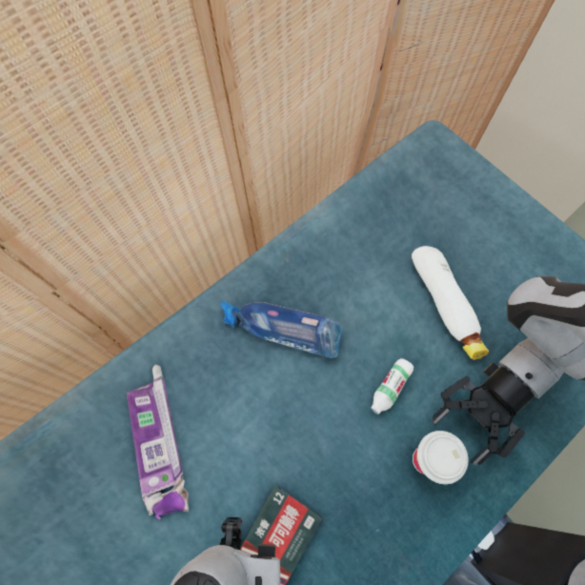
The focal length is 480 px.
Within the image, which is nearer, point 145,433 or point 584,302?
point 584,302

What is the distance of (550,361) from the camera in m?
0.802

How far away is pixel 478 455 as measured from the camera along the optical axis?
83.7 centimetres

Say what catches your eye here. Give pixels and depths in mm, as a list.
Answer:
- white bottle (444, 291): 990 mm
- blue plastic bottle (272, 317): 965 mm
- purple carton box (153, 478): 891 mm

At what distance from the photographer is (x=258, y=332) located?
0.972 metres

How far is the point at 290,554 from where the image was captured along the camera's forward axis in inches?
33.41

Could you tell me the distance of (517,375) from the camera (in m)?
0.814

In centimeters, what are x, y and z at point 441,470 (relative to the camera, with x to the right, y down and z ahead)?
(25.1, 29.9, 79.9)

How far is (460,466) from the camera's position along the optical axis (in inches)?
31.50

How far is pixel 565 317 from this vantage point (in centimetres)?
61.3

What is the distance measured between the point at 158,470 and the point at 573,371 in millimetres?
733

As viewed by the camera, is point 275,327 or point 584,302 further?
point 275,327

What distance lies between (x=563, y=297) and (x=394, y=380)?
379mm

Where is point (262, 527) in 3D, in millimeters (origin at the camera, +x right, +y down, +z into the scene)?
(-53, 424, 866)

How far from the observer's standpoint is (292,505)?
87.8cm

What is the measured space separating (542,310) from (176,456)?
0.690 meters

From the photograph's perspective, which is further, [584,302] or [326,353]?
[326,353]

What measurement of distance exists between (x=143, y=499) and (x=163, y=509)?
4.1 cm
